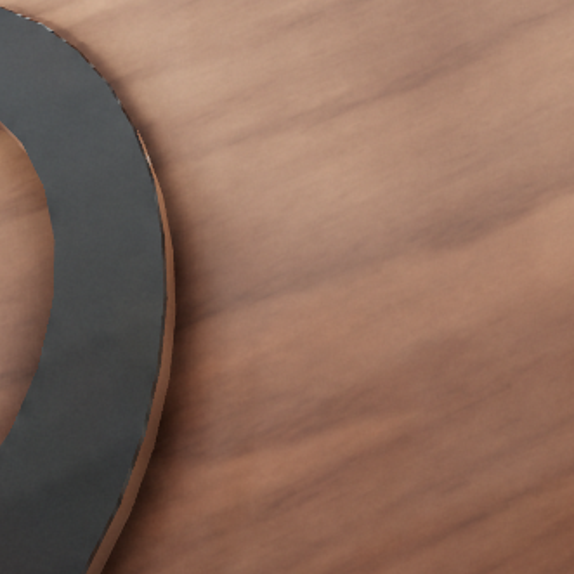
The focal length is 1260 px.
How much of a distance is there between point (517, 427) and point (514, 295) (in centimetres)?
1.9

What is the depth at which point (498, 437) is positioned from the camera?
166mm

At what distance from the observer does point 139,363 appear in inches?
6.61

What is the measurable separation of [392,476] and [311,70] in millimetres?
63

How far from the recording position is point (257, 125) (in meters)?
0.188

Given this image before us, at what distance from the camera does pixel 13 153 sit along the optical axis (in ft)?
0.628

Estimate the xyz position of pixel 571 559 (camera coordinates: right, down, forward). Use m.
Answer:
(0.037, 0.035, 0.159)

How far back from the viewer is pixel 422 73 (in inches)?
7.38

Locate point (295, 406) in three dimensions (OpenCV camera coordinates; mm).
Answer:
(1, 16, 171)

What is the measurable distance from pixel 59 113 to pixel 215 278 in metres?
0.033

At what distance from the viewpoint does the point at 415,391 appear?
0.170 metres

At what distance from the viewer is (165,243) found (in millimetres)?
174

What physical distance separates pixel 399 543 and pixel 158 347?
0.041 m

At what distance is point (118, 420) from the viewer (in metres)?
0.165

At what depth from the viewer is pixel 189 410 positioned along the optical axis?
17.3 cm

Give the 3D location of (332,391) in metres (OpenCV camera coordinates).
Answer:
(0.006, 0.014, 0.171)
